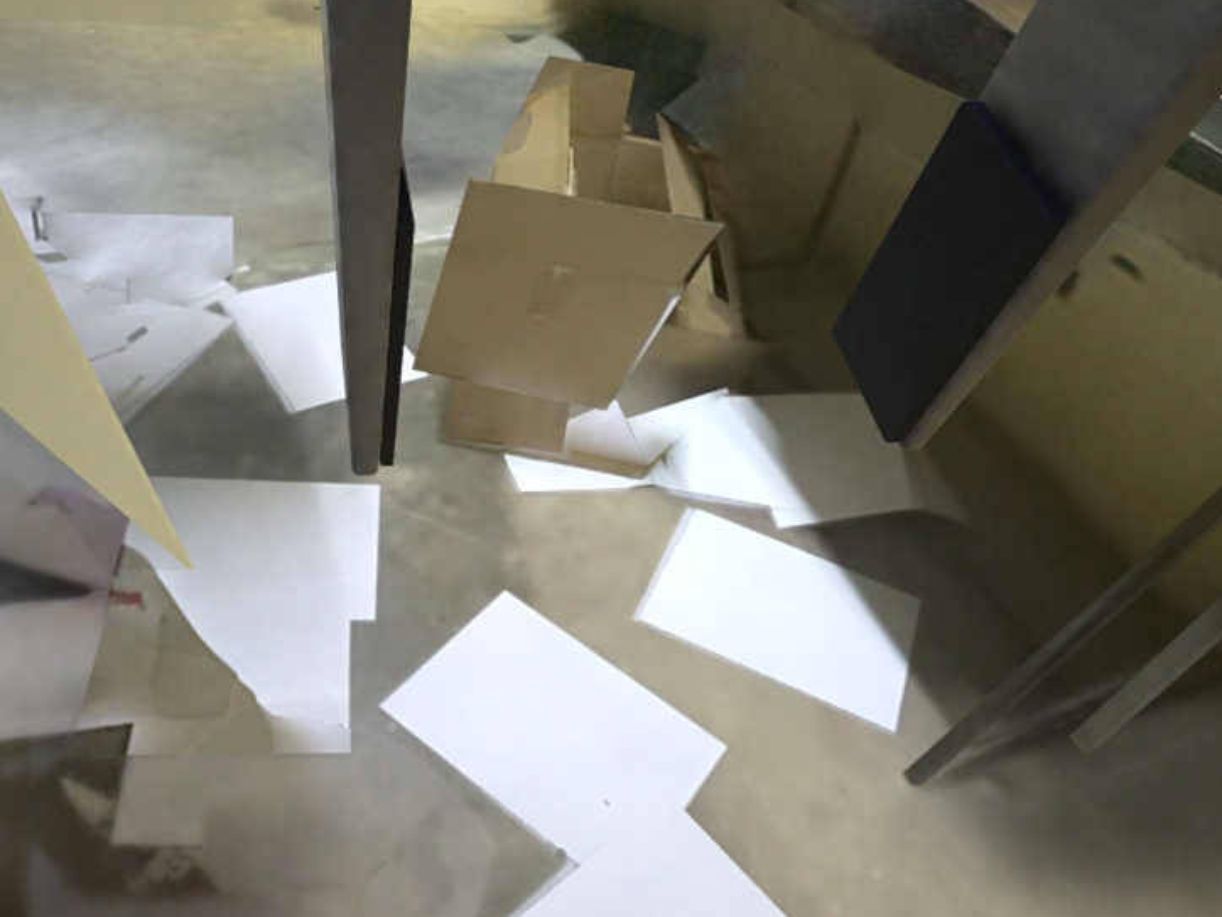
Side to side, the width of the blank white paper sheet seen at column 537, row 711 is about 1.1 ft.
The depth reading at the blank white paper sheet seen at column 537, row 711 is 4.1 ft.
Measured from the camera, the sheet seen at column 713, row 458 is 5.4 ft away.
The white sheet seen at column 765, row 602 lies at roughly 4.7 ft from the camera.
